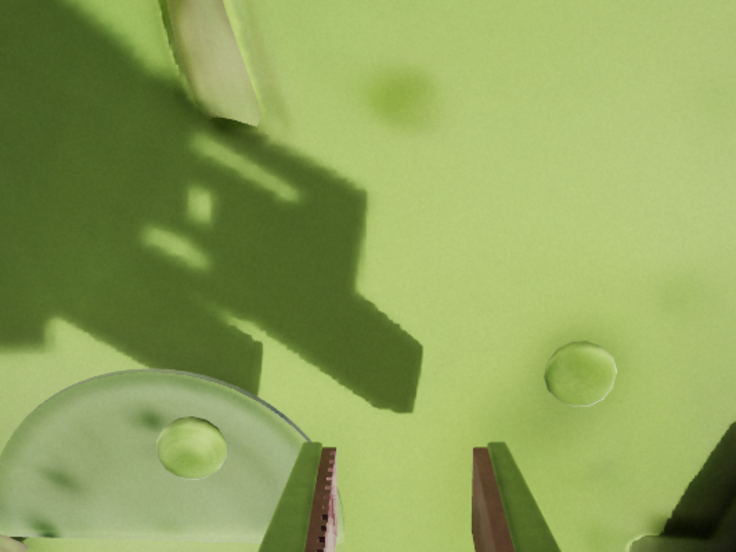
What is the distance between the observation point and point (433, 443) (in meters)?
0.24

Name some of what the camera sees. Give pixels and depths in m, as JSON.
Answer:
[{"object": "small green disc", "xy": [578, 382], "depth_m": 0.217}, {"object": "dried husk strip", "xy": [202, 14], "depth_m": 0.188}]

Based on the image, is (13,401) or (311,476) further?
(13,401)

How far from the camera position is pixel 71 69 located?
200 millimetres

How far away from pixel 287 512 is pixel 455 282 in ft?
0.23

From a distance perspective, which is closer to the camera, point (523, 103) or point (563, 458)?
point (523, 103)

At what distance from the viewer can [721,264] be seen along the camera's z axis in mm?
216

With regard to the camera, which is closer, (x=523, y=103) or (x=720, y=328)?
(x=523, y=103)

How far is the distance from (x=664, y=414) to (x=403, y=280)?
0.07 metres

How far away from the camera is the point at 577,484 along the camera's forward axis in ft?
0.79

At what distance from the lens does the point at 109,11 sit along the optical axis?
0.20 metres

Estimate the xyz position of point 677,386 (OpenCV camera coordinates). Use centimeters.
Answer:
(7.4, 2.6, 22.9)

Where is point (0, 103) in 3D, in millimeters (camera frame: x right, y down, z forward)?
(-77, -36, 203)

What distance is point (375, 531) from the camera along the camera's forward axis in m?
0.25

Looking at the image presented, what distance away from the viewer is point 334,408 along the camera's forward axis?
0.23 metres

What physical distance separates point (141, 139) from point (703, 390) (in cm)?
14.3

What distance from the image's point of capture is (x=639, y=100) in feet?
0.66
